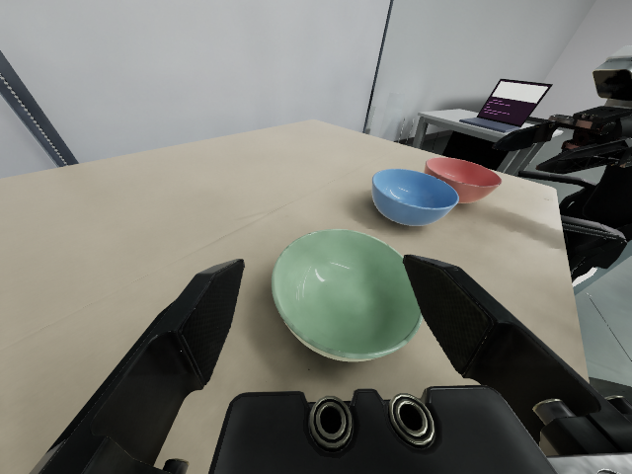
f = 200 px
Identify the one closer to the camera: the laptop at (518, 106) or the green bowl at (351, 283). The green bowl.
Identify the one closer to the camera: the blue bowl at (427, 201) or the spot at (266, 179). The blue bowl at (427, 201).
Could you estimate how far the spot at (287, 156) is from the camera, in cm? Approximately 53.5 cm.
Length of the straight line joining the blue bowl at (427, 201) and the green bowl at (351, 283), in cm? Approximately 24.0 cm.
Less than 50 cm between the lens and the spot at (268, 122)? No.
